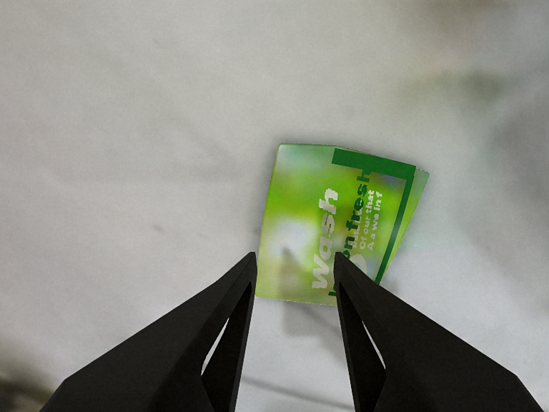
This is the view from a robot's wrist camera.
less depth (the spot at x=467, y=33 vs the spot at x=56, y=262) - The spot at x=467, y=33
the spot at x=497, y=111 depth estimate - 5.3 in
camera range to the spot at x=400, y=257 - 7.1 in
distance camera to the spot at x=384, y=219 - 6.0 in
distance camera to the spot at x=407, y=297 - 7.6 in
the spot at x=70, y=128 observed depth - 6.9 in
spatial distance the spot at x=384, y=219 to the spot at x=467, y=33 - 5.2 in
